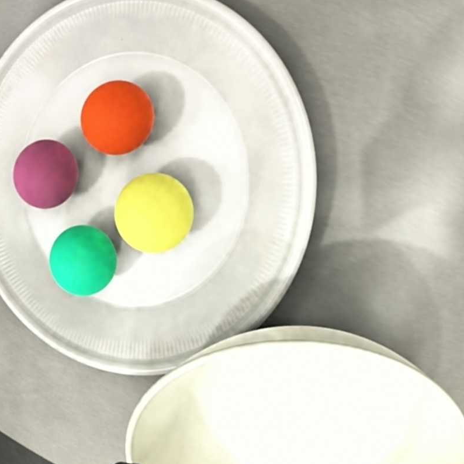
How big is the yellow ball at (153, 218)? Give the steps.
Real span ≈ 3.9 cm
Edge pixels: (153, 173), (153, 252)
Span in pixels = 252 - 173 = 79 px
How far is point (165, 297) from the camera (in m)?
0.22
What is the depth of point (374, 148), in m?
0.20
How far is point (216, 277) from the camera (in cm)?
21.1
